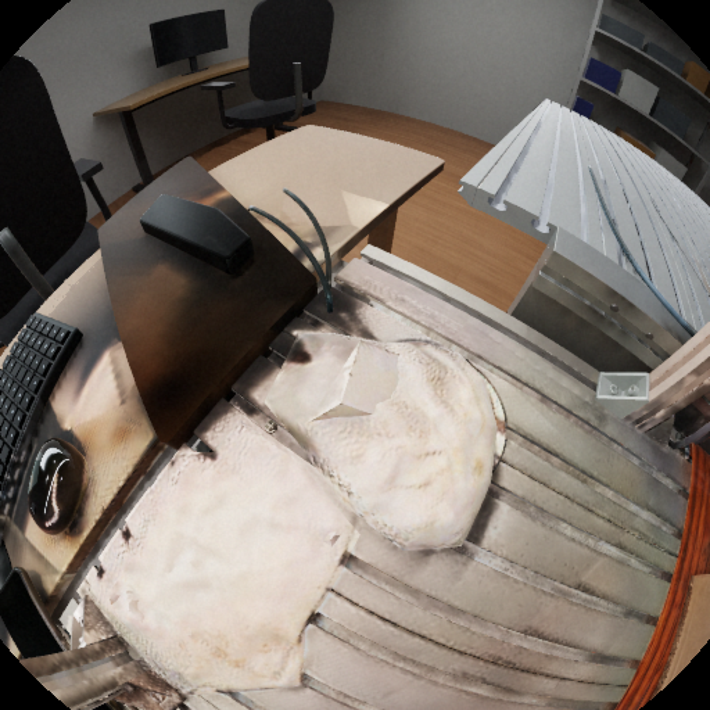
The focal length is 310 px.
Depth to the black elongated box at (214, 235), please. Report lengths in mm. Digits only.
242
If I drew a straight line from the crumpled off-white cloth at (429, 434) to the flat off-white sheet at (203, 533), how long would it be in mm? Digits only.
141
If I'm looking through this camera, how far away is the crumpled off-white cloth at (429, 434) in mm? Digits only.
163
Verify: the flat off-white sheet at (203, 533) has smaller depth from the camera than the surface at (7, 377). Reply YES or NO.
YES.
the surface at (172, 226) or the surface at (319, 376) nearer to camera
surface at (319, 376)
